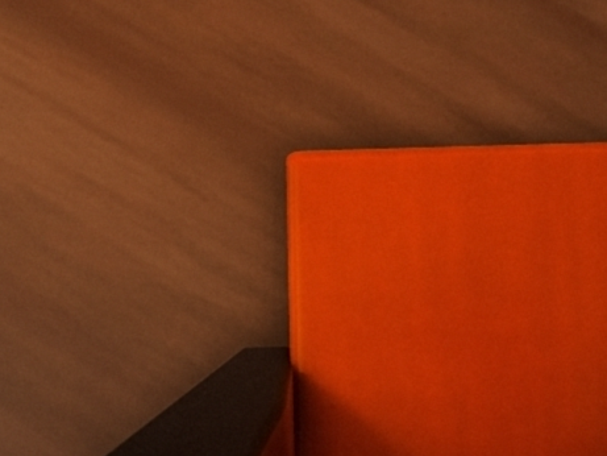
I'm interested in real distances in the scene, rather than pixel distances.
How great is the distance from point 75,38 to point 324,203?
41 mm

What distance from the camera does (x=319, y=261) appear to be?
0.104m

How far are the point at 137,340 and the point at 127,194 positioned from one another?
0.014 meters

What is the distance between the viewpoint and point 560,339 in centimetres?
10.2

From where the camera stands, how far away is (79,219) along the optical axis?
0.428 ft

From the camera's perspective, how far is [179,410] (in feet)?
0.300

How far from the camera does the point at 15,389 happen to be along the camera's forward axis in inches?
5.03

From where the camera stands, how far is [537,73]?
0.131 meters

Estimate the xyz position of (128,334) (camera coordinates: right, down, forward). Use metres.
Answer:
(-0.016, 0.010, 0.128)

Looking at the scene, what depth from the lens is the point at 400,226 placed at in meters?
0.104

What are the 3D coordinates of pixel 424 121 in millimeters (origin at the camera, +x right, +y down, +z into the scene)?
(12, -10, 131)

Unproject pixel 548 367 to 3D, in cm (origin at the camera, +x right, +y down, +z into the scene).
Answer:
(1.8, 1.0, 10.1)

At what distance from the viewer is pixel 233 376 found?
0.099 meters

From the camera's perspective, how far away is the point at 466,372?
102mm

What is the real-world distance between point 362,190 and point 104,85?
0.038 meters
